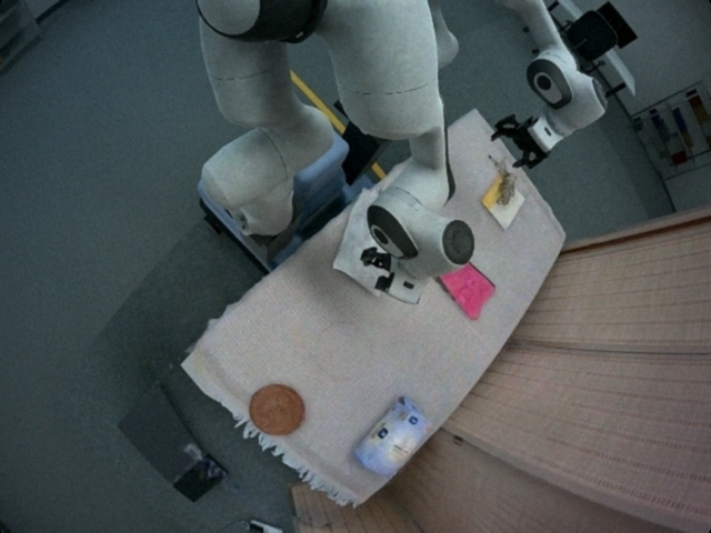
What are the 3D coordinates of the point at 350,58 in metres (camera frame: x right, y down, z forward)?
(-0.005, -0.188, 0.231)

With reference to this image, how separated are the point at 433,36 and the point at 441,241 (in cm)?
27.9

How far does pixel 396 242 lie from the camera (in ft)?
1.530

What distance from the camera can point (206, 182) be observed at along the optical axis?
43.1cm

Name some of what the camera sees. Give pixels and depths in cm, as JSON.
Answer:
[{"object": "brown round woven coaster", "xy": [286, 413], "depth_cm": 75.7}, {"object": "pink cloth", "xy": [474, 283], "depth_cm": 97.5}, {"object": "light blue tissue pack", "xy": [394, 446], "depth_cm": 72.0}]

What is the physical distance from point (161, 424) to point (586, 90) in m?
2.023

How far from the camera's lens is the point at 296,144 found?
0.453 metres

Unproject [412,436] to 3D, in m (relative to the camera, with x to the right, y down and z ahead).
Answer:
(0.158, 0.472, 0.743)

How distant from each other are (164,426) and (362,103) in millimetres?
1688

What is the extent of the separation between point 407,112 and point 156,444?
70.78 inches

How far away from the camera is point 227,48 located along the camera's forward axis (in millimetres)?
258

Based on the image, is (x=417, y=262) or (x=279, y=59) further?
(x=417, y=262)

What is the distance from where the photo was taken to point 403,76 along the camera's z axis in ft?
0.777

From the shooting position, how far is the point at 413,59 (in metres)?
0.225

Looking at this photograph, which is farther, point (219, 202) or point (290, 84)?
point (219, 202)

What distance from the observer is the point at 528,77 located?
47.2cm

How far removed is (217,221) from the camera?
134.1 cm

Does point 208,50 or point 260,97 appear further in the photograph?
point 260,97
